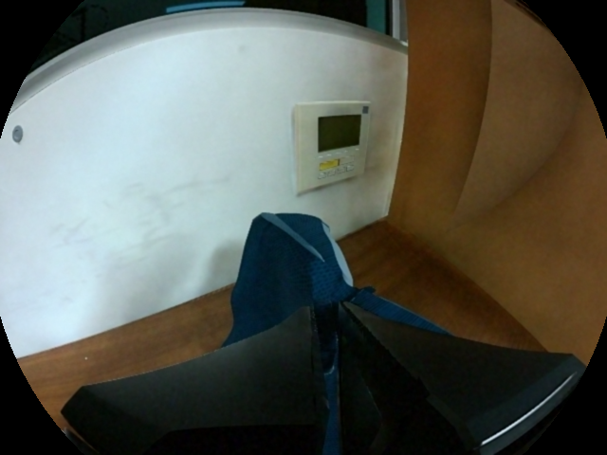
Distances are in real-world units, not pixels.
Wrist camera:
How distant is the spot at pixel (252, 263) from the spot at pixel (159, 291)? Roughly is fine.
Around 23 centimetres.
Judging by depth only, is the spot at pixel (92, 136) nearer to the viewer than the spot at pixel (176, 360)? Return a boolean.
true
Would the spot at pixel (252, 263) be farther from the viewpoint than the spot at pixel (331, 69)? Return a boolean.
false
The spot at pixel (472, 325) is how far from the camera? Roughly is fine.
It's 25 centimetres away.
Give me the depth of the spot at pixel (244, 283). Roughly is fine.
Depth: 16 centimetres.
The spot at pixel (159, 291) — depth? Roughly is fine.
Estimated at 27 centimetres.
what's the real distance the spot at pixel (92, 136) to the spot at pixel (176, 360)
Roughly is fine.
About 30 centimetres.
